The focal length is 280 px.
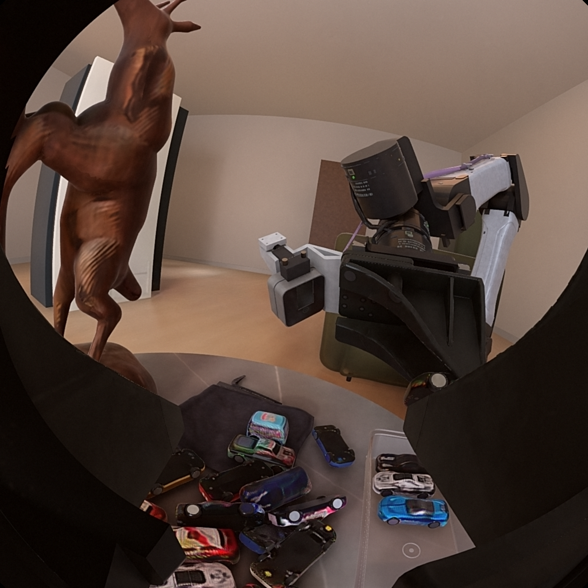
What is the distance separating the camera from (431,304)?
17.2 cm

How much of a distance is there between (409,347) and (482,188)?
0.272m

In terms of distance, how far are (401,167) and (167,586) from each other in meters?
0.358

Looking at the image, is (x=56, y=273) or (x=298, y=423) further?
(x=56, y=273)

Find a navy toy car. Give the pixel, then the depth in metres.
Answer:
(300, 486), 0.210 metres

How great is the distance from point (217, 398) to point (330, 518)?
0.210 meters

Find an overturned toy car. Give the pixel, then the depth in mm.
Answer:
(301, 558), 137 mm

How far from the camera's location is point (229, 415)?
0.322m

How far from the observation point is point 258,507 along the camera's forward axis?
17.0cm

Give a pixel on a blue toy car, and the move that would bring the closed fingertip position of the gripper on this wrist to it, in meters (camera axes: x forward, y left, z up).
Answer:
(330, 453), offset (0.164, -0.038, -0.124)

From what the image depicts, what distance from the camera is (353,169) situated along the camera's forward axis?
0.731 ft

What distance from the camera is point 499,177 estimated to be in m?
0.331

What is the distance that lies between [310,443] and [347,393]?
0.487 feet

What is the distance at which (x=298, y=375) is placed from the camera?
47.5cm

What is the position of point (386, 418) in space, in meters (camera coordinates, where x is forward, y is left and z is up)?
(0.369, -0.134, -0.180)

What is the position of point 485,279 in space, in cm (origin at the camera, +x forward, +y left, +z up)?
(38.5, -30.9, 2.4)

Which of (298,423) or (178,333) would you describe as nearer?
(298,423)

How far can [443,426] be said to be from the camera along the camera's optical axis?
69 mm

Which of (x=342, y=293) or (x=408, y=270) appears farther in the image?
(x=342, y=293)

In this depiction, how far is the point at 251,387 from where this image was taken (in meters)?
0.410
